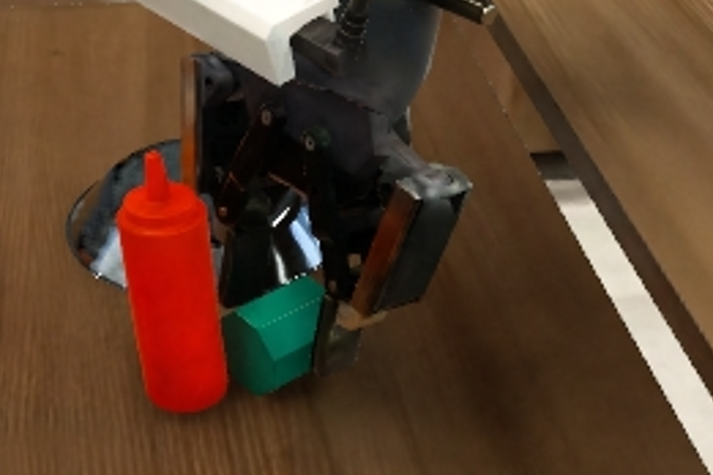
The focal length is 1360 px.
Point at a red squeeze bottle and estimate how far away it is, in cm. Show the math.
Location: (173, 383)
Endpoints: (128, 287), (215, 276)
Span in the image = sqrt((215 - 128)^2 + (287 - 276)^2) = 88 px
True span ≈ 3.4 cm
Depth = focal length * true span / span in the image = 1360 * 3.4 / 88 = 52.5 cm
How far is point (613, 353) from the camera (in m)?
0.619
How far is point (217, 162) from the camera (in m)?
0.575
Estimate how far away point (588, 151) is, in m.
0.501
